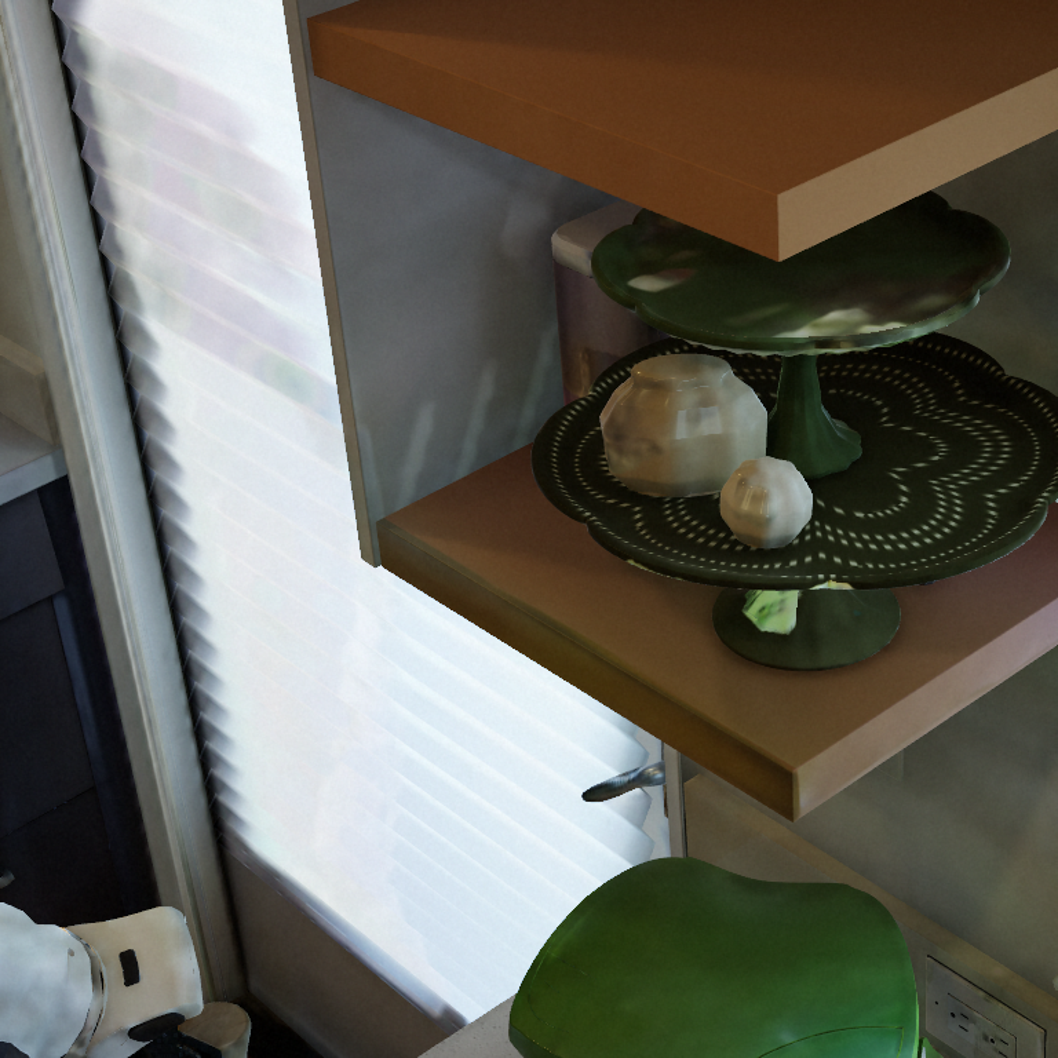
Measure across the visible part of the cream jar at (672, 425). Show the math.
True size ~ 9.4 cm
Edges: (600, 425), (767, 425)
Apparent size = 767 - 600 = 167 px
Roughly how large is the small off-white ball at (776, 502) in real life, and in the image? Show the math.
True size ~ 5.0 cm
Edges: (720, 502), (812, 502)
Apparent size = 812 - 720 = 92 px
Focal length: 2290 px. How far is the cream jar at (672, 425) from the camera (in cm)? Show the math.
Depth = focal length * true size / apparent size = 2290 * 9.4 / 167 = 128.9 cm
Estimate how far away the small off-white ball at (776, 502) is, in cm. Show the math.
Depth = focal length * true size / apparent size = 2290 * 5.0 / 92 = 124.5 cm
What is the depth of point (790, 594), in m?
1.373
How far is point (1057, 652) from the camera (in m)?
1.544
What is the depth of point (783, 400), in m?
1.312
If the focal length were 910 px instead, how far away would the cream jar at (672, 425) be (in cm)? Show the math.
Depth = focal length * true size / apparent size = 910 * 9.4 / 167 = 51.2 cm
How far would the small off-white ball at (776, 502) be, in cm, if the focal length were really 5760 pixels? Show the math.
Depth = focal length * true size / apparent size = 5760 * 5.0 / 92 = 313.0 cm
